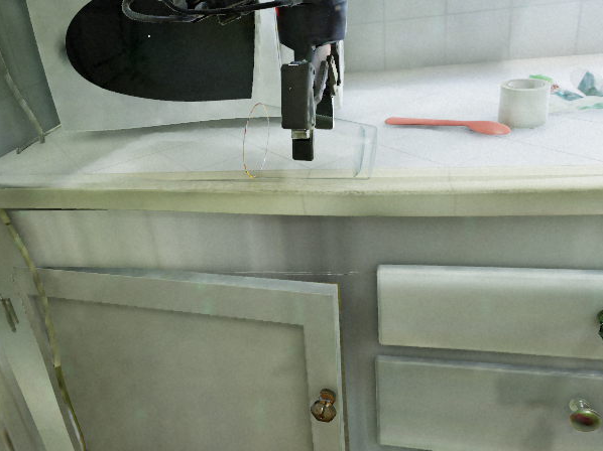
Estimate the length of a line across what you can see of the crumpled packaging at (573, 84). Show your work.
True size ≈ 5.2 cm
Edges: (573, 69), (575, 110)
Size in pixels = √((575 - 573)² + (110 - 69)²) = 41 px
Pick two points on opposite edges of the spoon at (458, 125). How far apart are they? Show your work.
True size ≈ 15.3 cm
Edges: (385, 123), (510, 128)
Size in pixels = √((510 - 385)² + (128 - 123)²) = 125 px
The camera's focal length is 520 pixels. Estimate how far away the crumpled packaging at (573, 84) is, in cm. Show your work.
Depth = focal length · true size / size in pixels = 520 · 5.2 / 41 = 66.0 cm
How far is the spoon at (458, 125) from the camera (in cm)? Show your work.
Depth = focal length · true size / size in pixels = 520 · 15.3 / 125 = 63.6 cm
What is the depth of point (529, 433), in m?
0.641
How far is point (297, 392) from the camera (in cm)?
67.7
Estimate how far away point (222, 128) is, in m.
0.806
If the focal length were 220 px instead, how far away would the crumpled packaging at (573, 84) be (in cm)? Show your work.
Depth = focal length · true size / size in pixels = 220 · 5.2 / 41 = 27.9 cm
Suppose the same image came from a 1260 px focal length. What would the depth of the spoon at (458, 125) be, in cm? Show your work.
Depth = focal length · true size / size in pixels = 1260 · 15.3 / 125 = 154.2 cm
